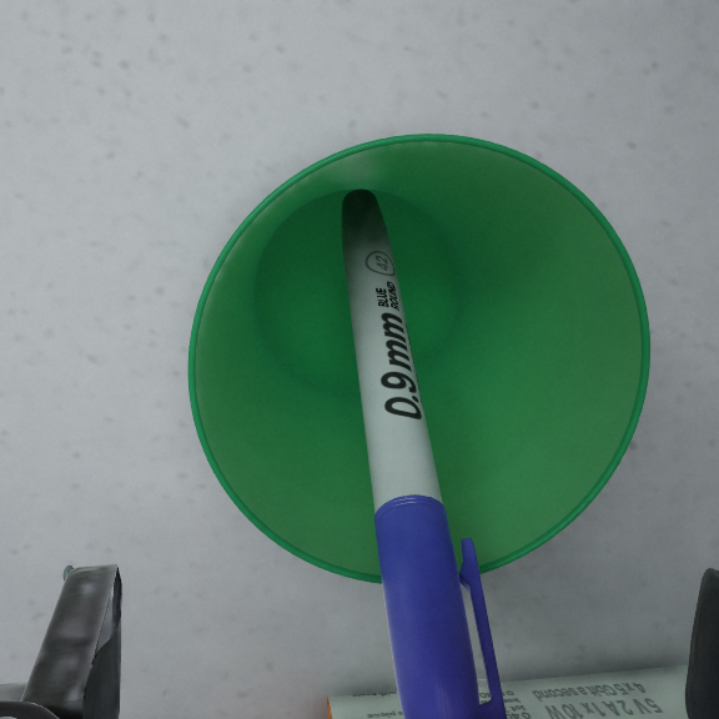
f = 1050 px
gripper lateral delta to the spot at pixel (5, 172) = Left: 3 inches
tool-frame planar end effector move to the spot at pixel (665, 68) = Right: 3 inches, up: 3 inches
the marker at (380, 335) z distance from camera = 8 inches
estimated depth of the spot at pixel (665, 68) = 10 inches
